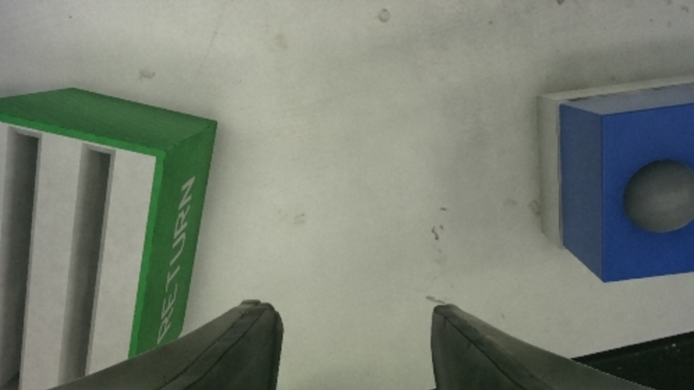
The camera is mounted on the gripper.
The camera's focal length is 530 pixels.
[request] Camera-to-spot at pixel x=193, y=166 range (millimeters)? Reply in plain English.
[reply] Looking through the camera, the spot at pixel x=193, y=166 is about 272 millimetres away.
[request] Not the pixel distance, the real one: how far is the spot at pixel x=388, y=78 from the spot at pixel x=213, y=163 (millimeters)? Reply in plain English.
[reply] The segment joining the spot at pixel x=388, y=78 and the spot at pixel x=213, y=163 has a length of 113 millimetres.
[request] Let me know whether the spot at pixel x=595, y=314 is farther from the camera than 500 millimetres.
[reply] No.
[request] Tell me if the spot at pixel x=388, y=78 is nearer to the camera than 600 millimetres.
[reply] Yes.
[request] The spot at pixel x=88, y=233 is further than the spot at pixel x=552, y=369 by how much (millimeters)? Reply in plain English.
[reply] With the spot at pixel x=552, y=369 set to zero depth, the spot at pixel x=88, y=233 sits at 165 millimetres.
[request] the depth at the spot at pixel x=213, y=163 (millimeters)? Reply in plain English.
[reply] The depth of the spot at pixel x=213, y=163 is 315 millimetres.
[request] What depth does the camera see the spot at pixel x=637, y=376 at (millimeters)? Reply in plain English.
[reply] The distance between the camera and the spot at pixel x=637, y=376 comes out to 354 millimetres.
